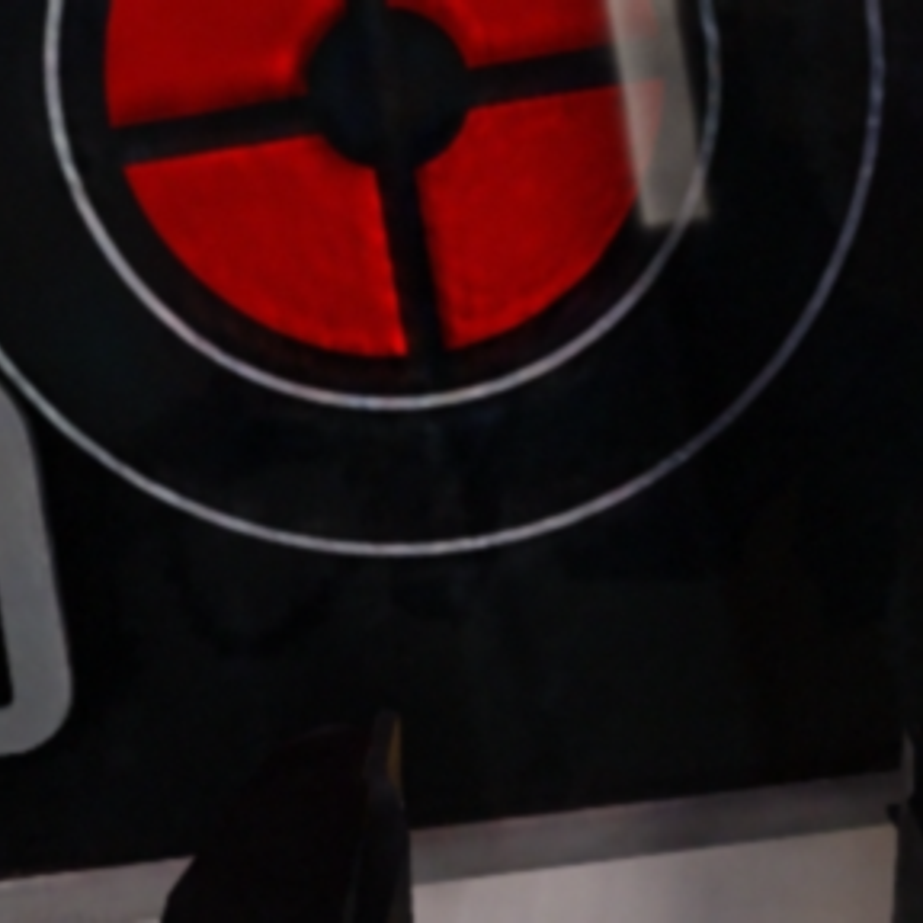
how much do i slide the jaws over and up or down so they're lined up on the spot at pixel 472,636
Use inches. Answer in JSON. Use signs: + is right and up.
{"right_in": -0.7, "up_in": 0.1}
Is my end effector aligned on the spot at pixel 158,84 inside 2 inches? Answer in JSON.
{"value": false}
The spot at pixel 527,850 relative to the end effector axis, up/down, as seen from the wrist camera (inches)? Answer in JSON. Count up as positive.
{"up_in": -0.9}
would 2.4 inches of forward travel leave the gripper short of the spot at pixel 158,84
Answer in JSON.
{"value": false}
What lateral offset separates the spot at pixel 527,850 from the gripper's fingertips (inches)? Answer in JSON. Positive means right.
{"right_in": -0.5}
